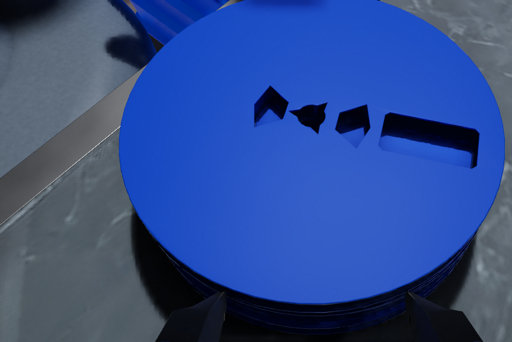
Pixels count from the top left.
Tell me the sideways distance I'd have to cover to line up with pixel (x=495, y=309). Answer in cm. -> right 8.6
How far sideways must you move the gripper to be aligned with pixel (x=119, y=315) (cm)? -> left 9.1
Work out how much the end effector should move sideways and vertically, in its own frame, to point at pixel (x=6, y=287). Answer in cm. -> left 14.8, then down 1.2
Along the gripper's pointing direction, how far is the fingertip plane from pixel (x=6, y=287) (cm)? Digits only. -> 3.6
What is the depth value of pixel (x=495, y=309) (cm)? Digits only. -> 23.1
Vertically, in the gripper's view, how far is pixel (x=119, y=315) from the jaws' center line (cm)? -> down 2.2
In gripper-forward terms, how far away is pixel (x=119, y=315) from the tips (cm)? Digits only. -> 2.7
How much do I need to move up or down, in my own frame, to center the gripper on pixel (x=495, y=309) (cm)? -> down 2.0
